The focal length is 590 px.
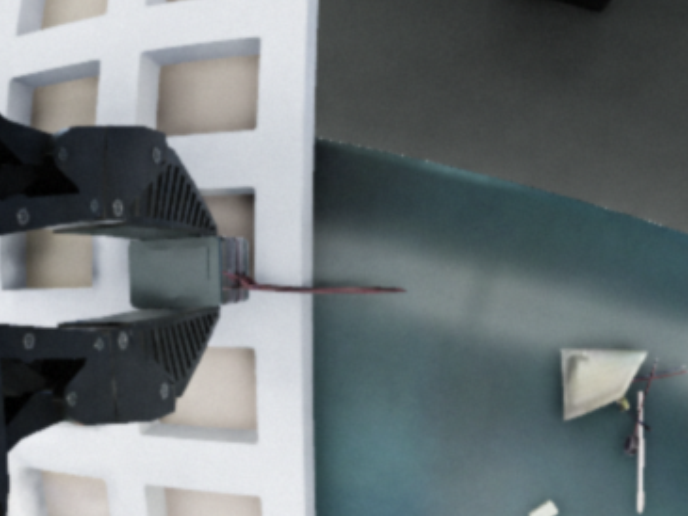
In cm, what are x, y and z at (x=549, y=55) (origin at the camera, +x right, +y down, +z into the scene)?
(24.3, -25.1, 65.2)

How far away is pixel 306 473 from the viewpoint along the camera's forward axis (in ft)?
0.796

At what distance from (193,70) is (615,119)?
1.790 ft

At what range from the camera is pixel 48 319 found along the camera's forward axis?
0.259 m

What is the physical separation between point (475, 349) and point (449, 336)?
0.044ft

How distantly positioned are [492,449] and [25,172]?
0.726 feet

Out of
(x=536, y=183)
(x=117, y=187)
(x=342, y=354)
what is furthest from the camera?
(x=536, y=183)

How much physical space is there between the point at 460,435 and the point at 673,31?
0.643 meters

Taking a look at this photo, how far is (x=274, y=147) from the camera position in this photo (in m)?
0.242

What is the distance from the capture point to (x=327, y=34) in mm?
693

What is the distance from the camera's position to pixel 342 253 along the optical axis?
263mm

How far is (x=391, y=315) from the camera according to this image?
0.849 feet

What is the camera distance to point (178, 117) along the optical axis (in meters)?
0.273

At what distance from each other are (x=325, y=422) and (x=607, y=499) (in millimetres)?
142

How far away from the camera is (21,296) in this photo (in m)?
0.262

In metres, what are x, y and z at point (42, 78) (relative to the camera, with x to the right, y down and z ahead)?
(-0.158, -0.098, 0.273)

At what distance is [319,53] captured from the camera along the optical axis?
694 millimetres

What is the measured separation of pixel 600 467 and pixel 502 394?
0.061 metres

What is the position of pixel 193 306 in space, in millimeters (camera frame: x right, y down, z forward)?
(-53, 16, 199)

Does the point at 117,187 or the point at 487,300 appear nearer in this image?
the point at 117,187

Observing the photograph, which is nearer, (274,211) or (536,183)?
(274,211)

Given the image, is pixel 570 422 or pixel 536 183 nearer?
pixel 570 422

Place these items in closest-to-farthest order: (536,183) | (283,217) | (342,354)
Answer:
(283,217) < (342,354) < (536,183)
